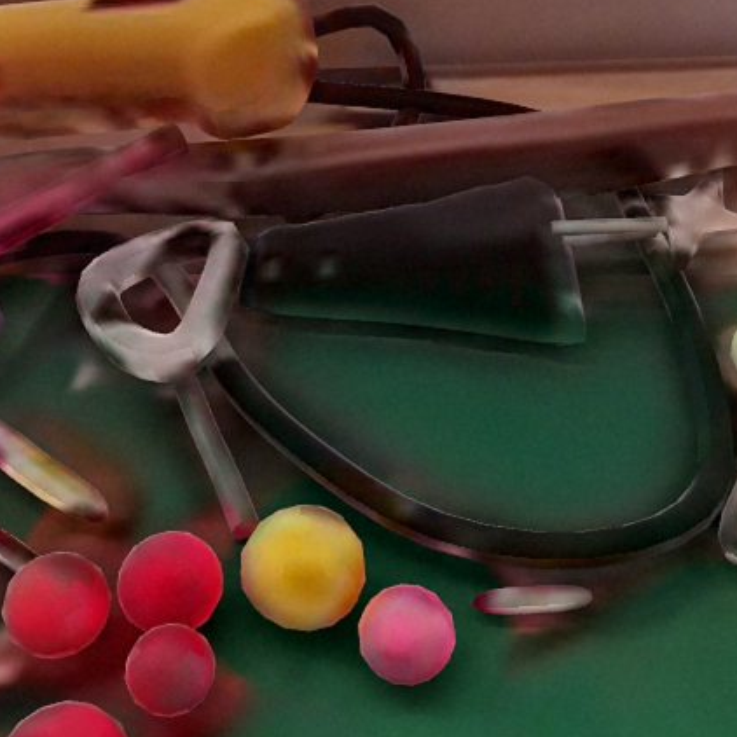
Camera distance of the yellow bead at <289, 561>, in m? 0.107 m
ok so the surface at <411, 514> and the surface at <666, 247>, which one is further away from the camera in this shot the surface at <666, 247>
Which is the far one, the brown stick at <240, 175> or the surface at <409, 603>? the brown stick at <240, 175>
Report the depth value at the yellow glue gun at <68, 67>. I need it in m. 0.160 m
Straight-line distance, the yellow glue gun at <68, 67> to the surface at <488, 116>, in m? 0.069 m
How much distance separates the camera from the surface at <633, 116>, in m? 0.172 m
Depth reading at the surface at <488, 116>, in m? 0.182 m
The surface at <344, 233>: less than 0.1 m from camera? no
